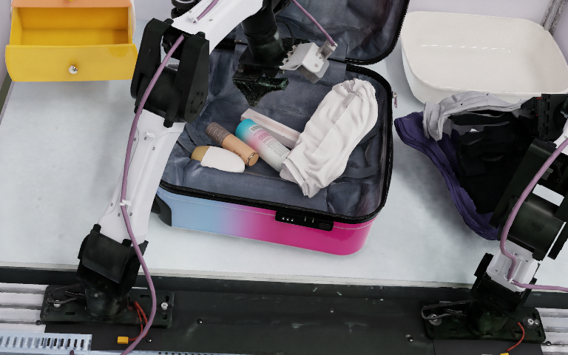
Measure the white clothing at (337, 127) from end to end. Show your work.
Actual size ≈ 23.0 cm
Endpoints: (299, 186), (368, 82)
Size in pixels = √((368 - 299)² + (186 - 82)²) = 125 px
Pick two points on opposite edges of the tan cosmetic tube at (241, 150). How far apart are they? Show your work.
Actual size ≈ 7.6 cm
Endpoints: (224, 138), (256, 161)
Size in pixels = √((256 - 224)² + (161 - 138)²) = 39 px
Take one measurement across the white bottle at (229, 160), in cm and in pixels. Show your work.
Actual size ≈ 7.7 cm
Endpoints: (204, 155), (244, 164)
Size in pixels = √((244 - 204)² + (164 - 155)²) = 41 px
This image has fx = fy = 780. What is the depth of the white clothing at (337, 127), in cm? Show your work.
Depth = focal length · actual size / size in pixels = 780 · 23.0 / 125 = 143.5 cm
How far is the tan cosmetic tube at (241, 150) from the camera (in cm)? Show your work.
Depth = focal length · actual size / size in pixels = 780 · 7.6 / 39 = 152.0 cm
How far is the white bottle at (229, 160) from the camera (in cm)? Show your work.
Depth = focal length · actual size / size in pixels = 780 · 7.7 / 41 = 146.5 cm
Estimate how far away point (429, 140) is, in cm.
143.8
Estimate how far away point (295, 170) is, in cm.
139.6
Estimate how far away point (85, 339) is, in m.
1.201
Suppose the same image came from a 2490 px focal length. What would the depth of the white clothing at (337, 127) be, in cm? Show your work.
Depth = focal length · actual size / size in pixels = 2490 · 23.0 / 125 = 458.2 cm
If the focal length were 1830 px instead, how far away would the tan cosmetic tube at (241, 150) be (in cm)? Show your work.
Depth = focal length · actual size / size in pixels = 1830 · 7.6 / 39 = 356.6 cm
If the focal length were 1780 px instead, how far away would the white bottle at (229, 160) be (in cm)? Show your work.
Depth = focal length · actual size / size in pixels = 1780 · 7.7 / 41 = 334.3 cm
